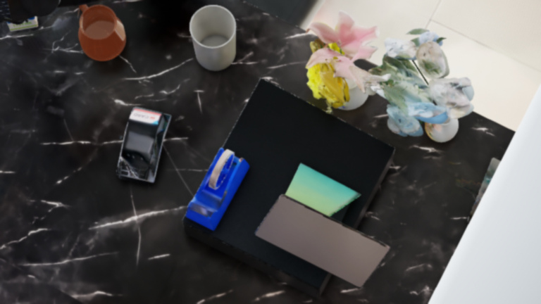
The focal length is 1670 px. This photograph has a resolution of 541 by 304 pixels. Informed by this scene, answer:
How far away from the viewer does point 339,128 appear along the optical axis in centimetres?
350.5

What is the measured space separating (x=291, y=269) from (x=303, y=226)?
14.8 cm

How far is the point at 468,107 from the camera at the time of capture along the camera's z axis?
3408mm

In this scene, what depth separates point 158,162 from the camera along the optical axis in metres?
3.555

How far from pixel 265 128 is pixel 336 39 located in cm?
23.8

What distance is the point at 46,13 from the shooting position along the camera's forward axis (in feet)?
10.403

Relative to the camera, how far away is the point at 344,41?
3.484 meters

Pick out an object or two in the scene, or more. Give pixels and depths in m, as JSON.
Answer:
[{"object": "tape roll", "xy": [222, 167], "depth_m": 3.373}, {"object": "green tablet sign", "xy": [318, 205], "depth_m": 3.322}, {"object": "black card payment terminal", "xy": [141, 124], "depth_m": 3.548}, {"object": "blue bouquet", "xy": [447, 96], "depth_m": 3.411}, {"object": "pink yellow bouquet", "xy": [339, 56], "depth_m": 3.462}]

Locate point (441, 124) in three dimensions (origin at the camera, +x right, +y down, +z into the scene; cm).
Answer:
(36.1, -5.7, 352.1)

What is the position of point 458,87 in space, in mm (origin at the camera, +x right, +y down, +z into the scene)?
(387, -133, 3425)

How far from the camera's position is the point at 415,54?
11.309ft

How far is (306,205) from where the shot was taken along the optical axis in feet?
10.789

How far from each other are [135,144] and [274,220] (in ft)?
1.329

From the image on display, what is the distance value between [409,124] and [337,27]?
10.28 inches

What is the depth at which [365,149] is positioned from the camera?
3490 millimetres
